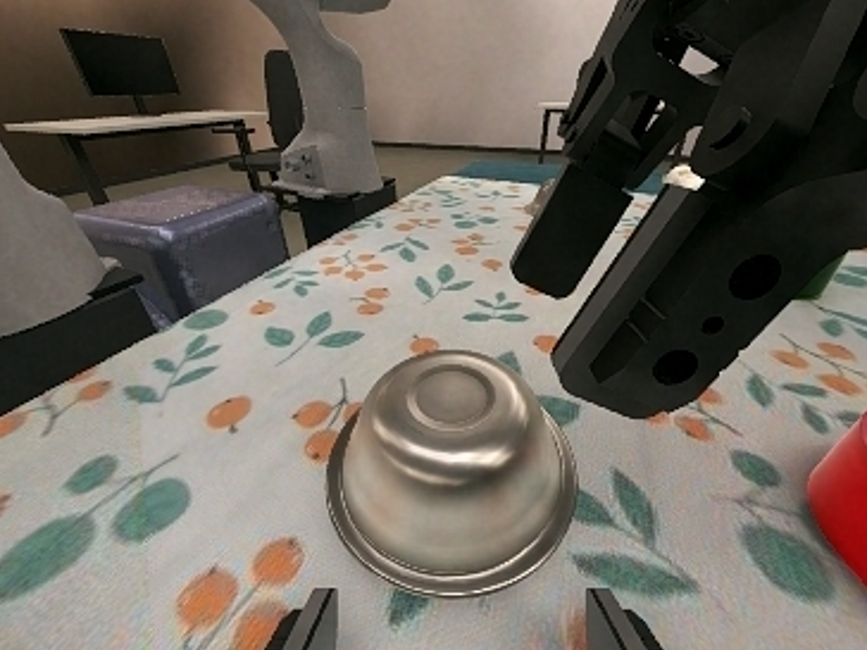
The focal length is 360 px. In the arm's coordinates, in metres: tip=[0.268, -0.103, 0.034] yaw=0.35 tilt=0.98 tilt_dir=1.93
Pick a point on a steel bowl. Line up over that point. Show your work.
Steel bowl: pixel (456, 429)
Where the gripper would land: (460, 634)
Gap right in the image: about -0.001 m
Gap up in the image: about 0.056 m
Image right, in the arm's axes = (cos(yaw), sin(yaw)) = (cos(0.35), sin(0.35)) = (0.939, 0.343)
Image up, in the arm's axes = (-sin(yaw), cos(yaw)) = (-0.343, 0.939)
Move = gap right * image right + gap up * image up = -0.001 * (0.939, 0.343) + 0.056 * (-0.343, 0.939) = (-0.020, 0.052) m
Goal = tip + move = (0.268, -0.103) + (-0.020, 0.052) = (0.248, -0.051) m
Distance to move = sqrt((-0.020)^2 + 0.052^2) = 0.056 m
Already lined up (within 0.02 m)? 0.056 >= 0.02, so no
